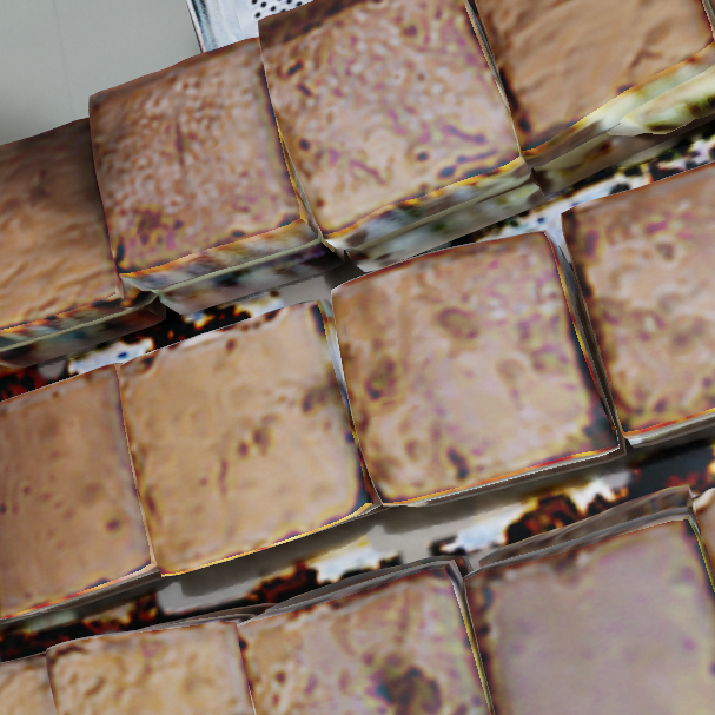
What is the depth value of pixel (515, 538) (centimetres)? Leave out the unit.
30.5

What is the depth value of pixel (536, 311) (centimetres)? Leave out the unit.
27.4

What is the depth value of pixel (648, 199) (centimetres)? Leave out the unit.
26.9

